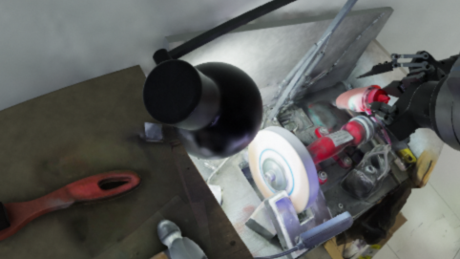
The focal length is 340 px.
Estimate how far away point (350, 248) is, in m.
1.338
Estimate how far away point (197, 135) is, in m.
0.366
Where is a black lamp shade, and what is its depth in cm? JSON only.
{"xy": [222, 98], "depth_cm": 35.7}
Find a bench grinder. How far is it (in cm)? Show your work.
Position in the image: (280, 163)
Opposite edges: (262, 129), (303, 210)
Span in the image = √((303 - 262)² + (210 - 129)²) = 91 px
Actual span ≈ 13.8 cm
Distance = focal length · actual span / span in the image = 340 · 13.8 / 91 = 51.6 cm
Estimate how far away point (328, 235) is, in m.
0.430
